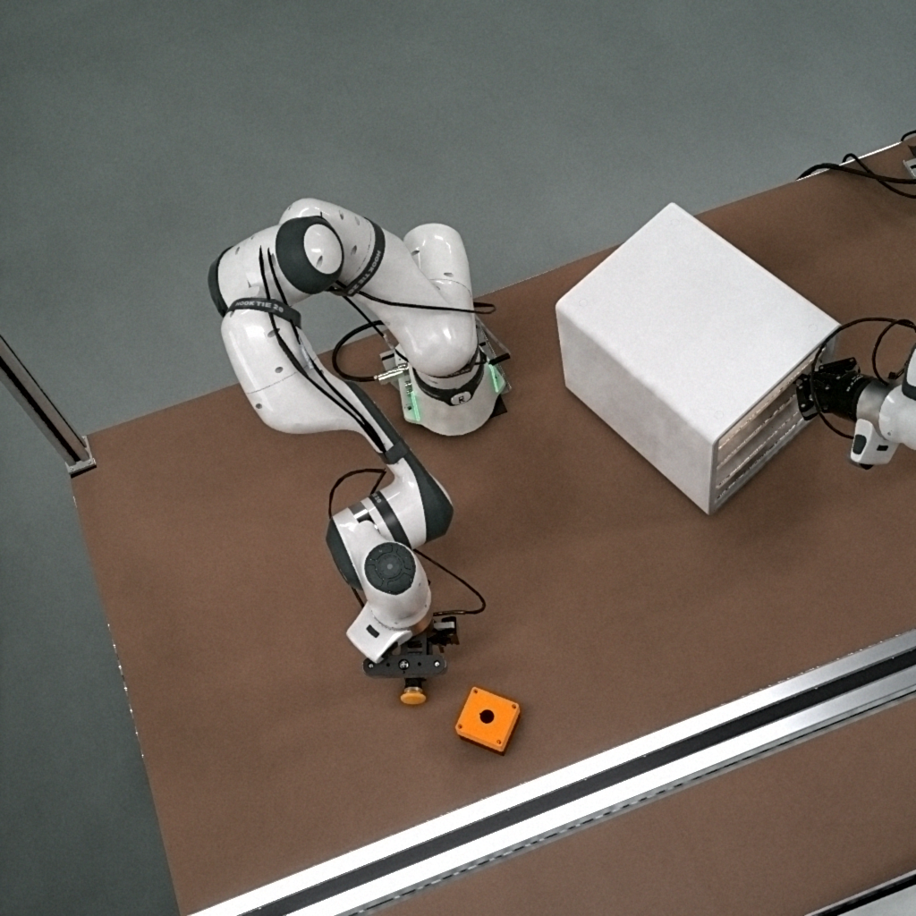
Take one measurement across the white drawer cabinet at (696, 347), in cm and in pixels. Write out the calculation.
Real span ~ 37.6 cm
Edges: (619, 434), (766, 271)
Span in pixels = sqrt((766 - 619)**2 + (434 - 271)**2) = 219 px
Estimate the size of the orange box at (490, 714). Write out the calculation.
Real span ~ 8.8 cm
Edges: (478, 746), (498, 696)
Span in pixels = sqrt((498 - 478)**2 + (746 - 696)**2) = 54 px
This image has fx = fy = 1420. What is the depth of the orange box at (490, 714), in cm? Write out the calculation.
Depth = focal length * real span / span in pixels = 1420 * 8.8 / 54 = 231.4 cm
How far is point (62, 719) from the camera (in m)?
3.125
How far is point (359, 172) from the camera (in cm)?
370.5
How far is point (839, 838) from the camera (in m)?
2.124
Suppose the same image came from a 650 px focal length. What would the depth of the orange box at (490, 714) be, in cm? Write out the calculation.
Depth = focal length * real span / span in pixels = 650 * 8.8 / 54 = 105.9 cm
